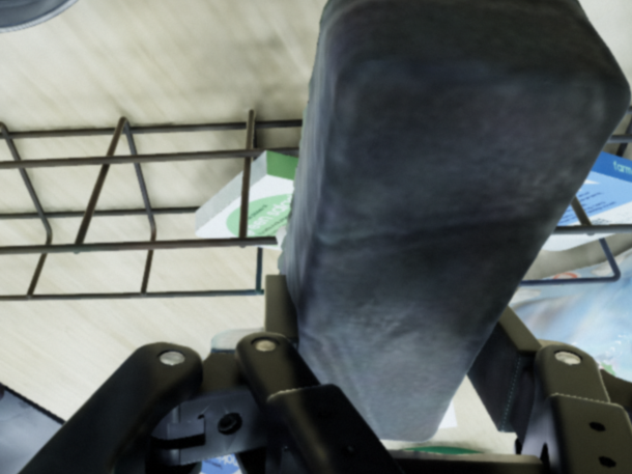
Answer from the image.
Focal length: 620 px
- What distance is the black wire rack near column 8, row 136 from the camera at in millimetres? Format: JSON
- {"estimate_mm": 338}
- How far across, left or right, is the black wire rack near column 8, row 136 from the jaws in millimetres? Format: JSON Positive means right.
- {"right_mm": -170}
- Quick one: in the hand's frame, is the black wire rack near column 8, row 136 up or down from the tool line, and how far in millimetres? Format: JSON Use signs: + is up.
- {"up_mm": 11}
